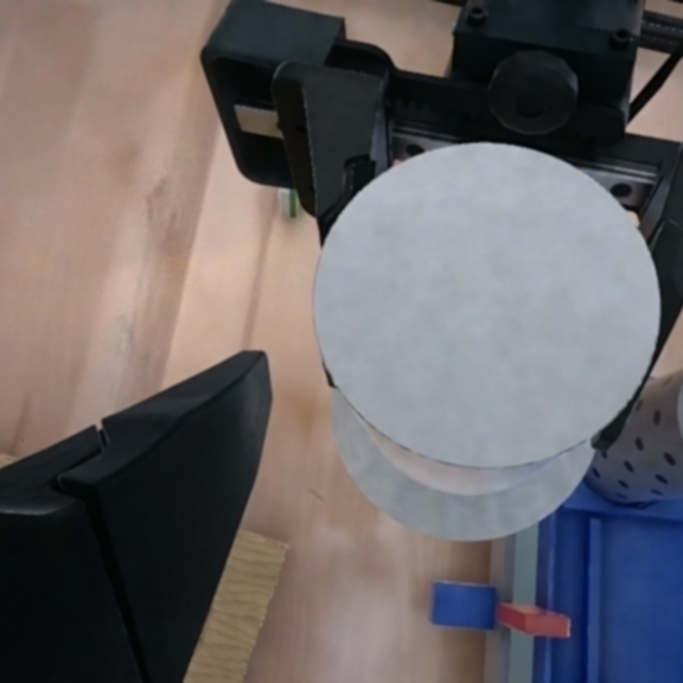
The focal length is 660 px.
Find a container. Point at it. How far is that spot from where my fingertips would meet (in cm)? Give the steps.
Where the fingertips would meet: at (484, 384), depth ~ 11.2 cm
Container: at (504, 270), depth ~ 11.1 cm
Forward = object depth - fingertip depth = 11.1 - 11.2 = -0.1 cm
Right of the fingertips ~ 0.3 cm
Down from the fingertips ~ -1.9 cm
Straight-line distance = sqrt(forward**2 + right**2 + down**2) = sqrt((-0.1)**2 + 0.3**2 + (-1.9)**2) = 1.9 cm
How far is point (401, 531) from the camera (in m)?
0.399
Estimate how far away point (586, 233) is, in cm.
11.2
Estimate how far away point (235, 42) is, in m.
0.174
